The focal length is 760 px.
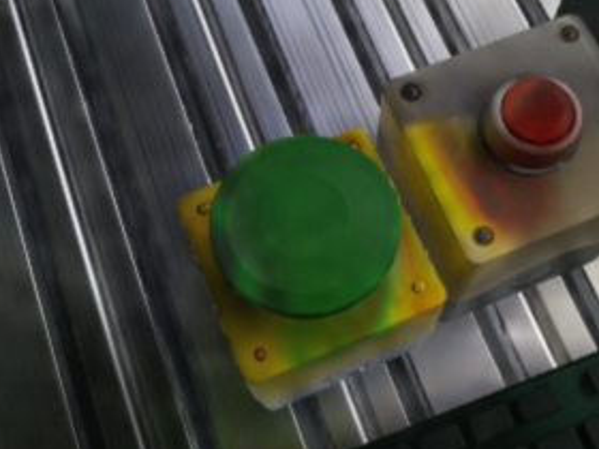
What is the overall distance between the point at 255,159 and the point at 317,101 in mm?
122

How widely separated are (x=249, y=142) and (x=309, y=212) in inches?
4.98

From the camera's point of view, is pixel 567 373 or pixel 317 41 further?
pixel 317 41

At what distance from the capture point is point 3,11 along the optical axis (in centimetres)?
36.2

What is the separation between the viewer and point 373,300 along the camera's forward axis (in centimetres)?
23.4

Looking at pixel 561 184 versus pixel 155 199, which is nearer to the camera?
pixel 561 184

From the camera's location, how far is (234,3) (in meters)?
0.358

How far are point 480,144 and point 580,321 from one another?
0.104 metres

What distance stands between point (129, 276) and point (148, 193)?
0.037 meters

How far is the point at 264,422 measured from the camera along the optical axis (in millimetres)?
292

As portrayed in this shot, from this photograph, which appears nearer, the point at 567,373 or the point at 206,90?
the point at 567,373

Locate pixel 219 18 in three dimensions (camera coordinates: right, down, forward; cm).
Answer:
(-3.7, -9.5, 35.6)

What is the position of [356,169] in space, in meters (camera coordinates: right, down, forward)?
(0.016, -0.016, 0.219)

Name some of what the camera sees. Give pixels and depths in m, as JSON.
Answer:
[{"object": "yellow button box", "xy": [339, 261], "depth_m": 0.209}]

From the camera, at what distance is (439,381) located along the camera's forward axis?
0.962ft

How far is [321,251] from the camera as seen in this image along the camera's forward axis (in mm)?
210

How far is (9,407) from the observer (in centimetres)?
29.9

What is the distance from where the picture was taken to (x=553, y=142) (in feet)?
0.734
